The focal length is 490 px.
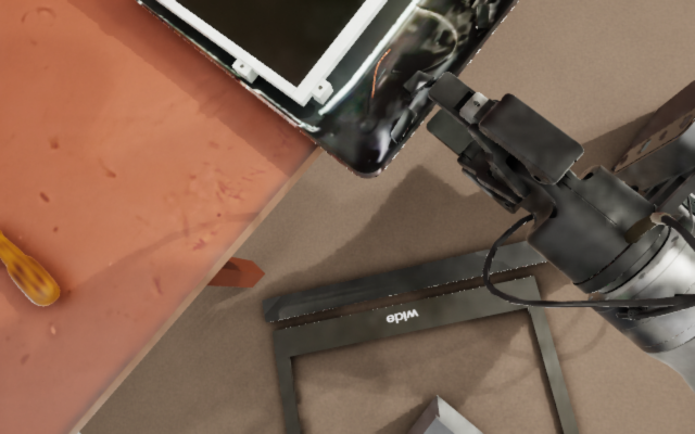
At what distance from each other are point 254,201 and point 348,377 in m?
0.52

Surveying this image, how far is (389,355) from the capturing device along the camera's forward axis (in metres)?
0.84

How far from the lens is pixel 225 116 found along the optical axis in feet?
1.44

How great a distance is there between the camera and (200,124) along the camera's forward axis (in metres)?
0.44

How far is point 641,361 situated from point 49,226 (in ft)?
2.75

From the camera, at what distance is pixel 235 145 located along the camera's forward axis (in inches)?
17.04

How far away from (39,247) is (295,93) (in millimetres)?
275

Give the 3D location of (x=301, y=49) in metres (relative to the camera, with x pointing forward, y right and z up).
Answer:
(0.393, -0.037, 0.133)

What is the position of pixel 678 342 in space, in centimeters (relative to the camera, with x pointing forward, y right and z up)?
(31.1, 20.8, -7.9)

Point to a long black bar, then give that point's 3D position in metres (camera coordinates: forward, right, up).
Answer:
(357, 289), at (0.849, 0.018, -0.124)

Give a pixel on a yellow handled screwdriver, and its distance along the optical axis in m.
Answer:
[24,272], 0.419 m

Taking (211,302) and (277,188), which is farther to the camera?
(211,302)

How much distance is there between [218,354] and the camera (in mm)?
890

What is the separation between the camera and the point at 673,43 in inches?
33.57

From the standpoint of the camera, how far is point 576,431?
2.534 ft

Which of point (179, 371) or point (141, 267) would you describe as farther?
point (179, 371)

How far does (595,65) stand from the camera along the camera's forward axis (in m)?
0.87

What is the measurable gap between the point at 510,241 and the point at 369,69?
0.52m
